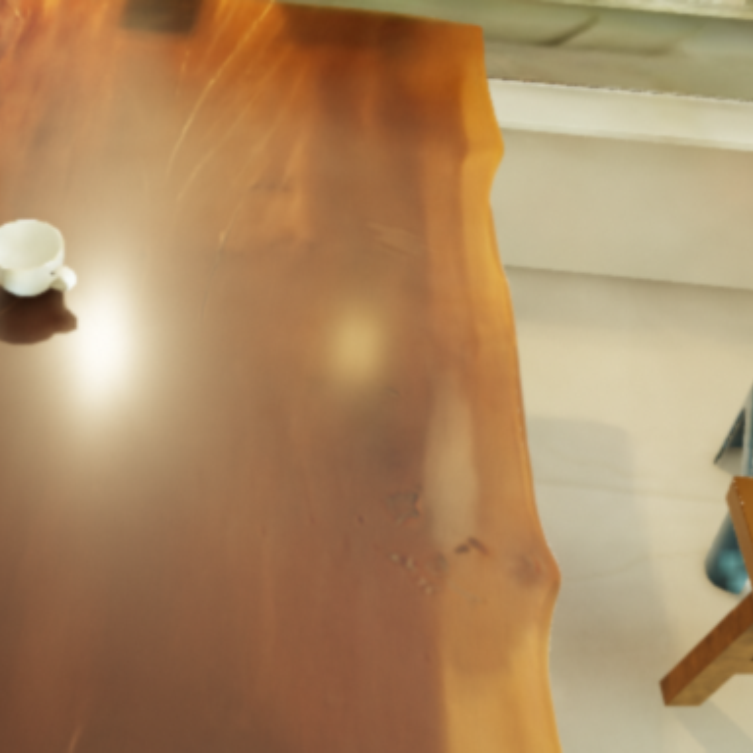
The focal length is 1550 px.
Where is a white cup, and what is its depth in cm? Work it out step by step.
Position in the image: (26, 242)
Edges: (15, 221), (39, 294)
Size in pixels = sqrt((39 - 15)^2 + (294 - 221)^2) = 77 px
Physical size: about 10.8 cm
Depth = focal length * physical size / size in pixels = 1550 * 10.8 / 77 = 217.4 cm
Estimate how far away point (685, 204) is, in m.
2.998
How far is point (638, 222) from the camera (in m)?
3.042
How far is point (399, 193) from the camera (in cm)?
225.0
